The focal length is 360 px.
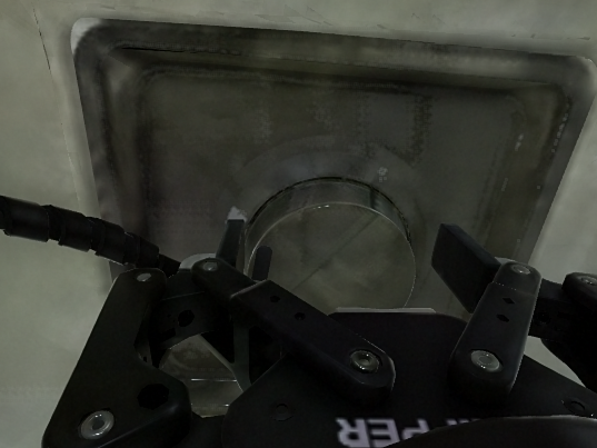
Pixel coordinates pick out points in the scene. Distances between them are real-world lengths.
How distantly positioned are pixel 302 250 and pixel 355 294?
1.48 inches

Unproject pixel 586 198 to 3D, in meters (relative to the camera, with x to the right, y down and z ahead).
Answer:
(0.144, -0.012, 0.185)

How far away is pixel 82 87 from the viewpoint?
0.148 meters

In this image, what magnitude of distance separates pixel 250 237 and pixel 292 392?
0.407ft

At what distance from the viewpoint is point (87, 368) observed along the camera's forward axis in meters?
0.071

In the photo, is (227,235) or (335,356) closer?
(335,356)

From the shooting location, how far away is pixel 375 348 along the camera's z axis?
0.076 metres

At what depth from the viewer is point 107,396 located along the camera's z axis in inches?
2.59

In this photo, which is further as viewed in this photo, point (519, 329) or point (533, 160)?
point (533, 160)

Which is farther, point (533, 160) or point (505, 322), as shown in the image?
point (533, 160)

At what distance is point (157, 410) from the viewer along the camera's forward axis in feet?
0.209

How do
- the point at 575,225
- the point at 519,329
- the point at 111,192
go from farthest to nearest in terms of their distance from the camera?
1. the point at 575,225
2. the point at 111,192
3. the point at 519,329

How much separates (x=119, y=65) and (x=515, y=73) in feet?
0.556

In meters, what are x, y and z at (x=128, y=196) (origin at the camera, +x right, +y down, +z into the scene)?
(-0.085, -0.014, 0.177)

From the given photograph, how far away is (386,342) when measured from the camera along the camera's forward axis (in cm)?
8.8

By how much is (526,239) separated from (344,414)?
169 millimetres

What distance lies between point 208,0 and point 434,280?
19.0 centimetres

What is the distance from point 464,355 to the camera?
76mm

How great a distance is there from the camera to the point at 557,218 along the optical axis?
0.619 ft

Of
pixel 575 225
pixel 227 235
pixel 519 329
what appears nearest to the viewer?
pixel 519 329

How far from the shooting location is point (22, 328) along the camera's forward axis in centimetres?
19.4

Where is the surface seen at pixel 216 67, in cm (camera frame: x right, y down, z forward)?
(-3.8, -7.2, 16.6)

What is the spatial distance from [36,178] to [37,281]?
0.058m
